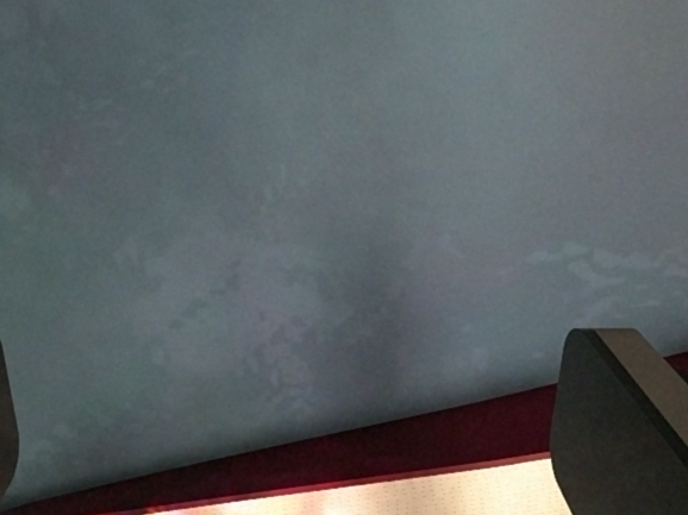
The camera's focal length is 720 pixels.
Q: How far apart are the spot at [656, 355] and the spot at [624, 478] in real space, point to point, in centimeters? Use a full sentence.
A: The segment joining the spot at [656, 355] and the spot at [624, 478] has a length of 1.5 centimeters.
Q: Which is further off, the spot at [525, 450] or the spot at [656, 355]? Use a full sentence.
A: Of the spot at [525, 450] and the spot at [656, 355], the more remote from the camera is the spot at [525, 450].
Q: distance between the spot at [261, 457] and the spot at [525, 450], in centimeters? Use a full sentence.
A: Going straight from the spot at [261, 457] to the spot at [525, 450] covers 7.8 centimeters.
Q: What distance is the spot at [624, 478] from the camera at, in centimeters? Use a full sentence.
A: Looking through the camera, the spot at [624, 478] is about 7.4 centimeters away.
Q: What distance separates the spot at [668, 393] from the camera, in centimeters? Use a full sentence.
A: Measured from the camera, the spot at [668, 393] is 7.3 centimeters away.
